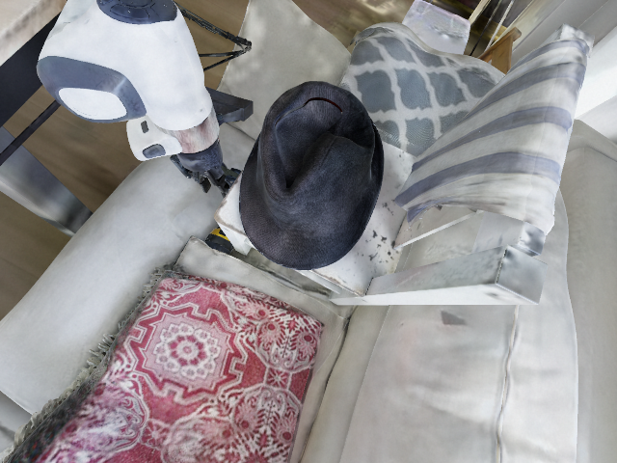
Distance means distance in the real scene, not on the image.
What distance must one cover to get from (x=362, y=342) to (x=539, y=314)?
0.299 meters

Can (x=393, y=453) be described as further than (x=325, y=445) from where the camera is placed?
No

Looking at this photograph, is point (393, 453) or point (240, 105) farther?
point (240, 105)

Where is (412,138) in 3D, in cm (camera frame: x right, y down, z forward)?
(23.0, -21.2, 64.8)

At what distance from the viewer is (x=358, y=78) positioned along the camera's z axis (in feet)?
1.980

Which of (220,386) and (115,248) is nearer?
(220,386)

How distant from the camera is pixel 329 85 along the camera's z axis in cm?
34.4

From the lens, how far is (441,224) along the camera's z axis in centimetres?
33.2

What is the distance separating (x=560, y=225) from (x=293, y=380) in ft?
1.636

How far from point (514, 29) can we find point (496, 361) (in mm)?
961

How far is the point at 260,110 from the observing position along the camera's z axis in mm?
704

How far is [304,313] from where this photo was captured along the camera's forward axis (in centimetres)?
54.6

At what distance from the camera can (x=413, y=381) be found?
1.276ft

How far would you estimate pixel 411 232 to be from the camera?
0.406 meters

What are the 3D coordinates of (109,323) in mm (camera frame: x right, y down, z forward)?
(-382, 175, 491)

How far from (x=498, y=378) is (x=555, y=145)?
0.276m

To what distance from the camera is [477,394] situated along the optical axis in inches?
13.77
